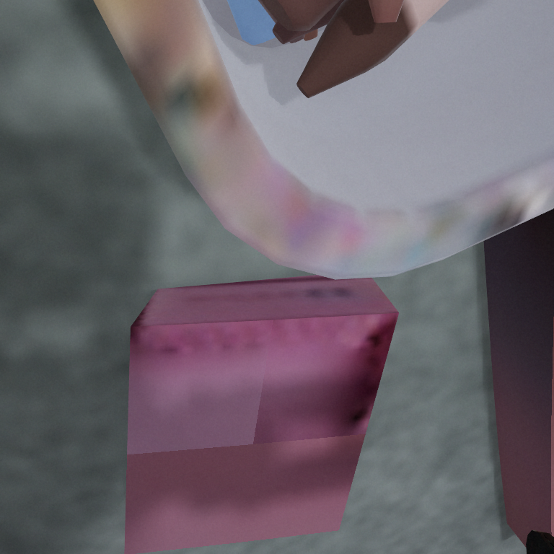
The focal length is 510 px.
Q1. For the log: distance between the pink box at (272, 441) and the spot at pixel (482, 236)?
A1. About 3.5 in apart.

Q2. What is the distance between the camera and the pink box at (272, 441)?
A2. The camera is 5.2 in from the pink box at (272, 441).

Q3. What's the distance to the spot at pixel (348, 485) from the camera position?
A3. The depth is 5.7 in.

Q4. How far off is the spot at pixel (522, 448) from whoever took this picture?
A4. About 7.6 in.

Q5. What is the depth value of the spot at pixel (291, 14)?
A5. Estimated at 2.4 in.

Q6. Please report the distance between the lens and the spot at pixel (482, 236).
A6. Estimated at 2.5 in.

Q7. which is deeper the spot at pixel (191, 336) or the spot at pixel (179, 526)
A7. That would be the spot at pixel (179, 526).

